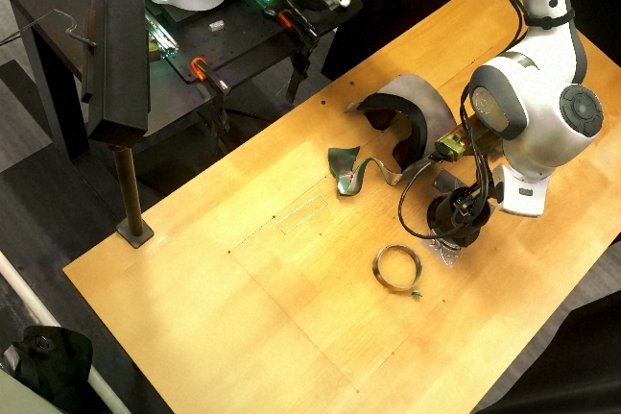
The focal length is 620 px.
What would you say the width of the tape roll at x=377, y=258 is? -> Approximately 8.7 centimetres.
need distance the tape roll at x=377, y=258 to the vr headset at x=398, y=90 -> Approximately 32.8 centimetres.
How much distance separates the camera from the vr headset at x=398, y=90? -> Approximately 116.8 centimetres.
